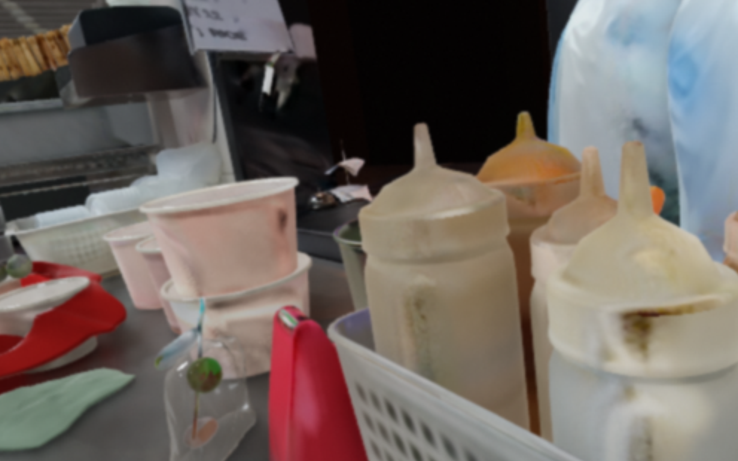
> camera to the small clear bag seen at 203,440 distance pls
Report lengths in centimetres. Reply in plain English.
The z-distance from the camera to the small clear bag seen at 203,440 is 31.5 centimeters.
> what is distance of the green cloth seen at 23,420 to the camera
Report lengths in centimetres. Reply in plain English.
The z-distance from the camera to the green cloth seen at 23,420 is 41.4 centimeters.
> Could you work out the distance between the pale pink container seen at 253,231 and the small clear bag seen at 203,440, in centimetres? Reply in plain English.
Between the pale pink container seen at 253,231 and the small clear bag seen at 203,440, the distance is 17.0 centimeters.
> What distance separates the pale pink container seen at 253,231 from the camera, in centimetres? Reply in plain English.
The camera is separated from the pale pink container seen at 253,231 by 42.7 centimeters.
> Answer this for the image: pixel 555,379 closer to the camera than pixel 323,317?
Yes.
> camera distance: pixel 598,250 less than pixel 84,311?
Yes.
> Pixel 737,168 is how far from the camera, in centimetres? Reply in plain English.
The camera sees pixel 737,168 at a depth of 24.1 centimeters.
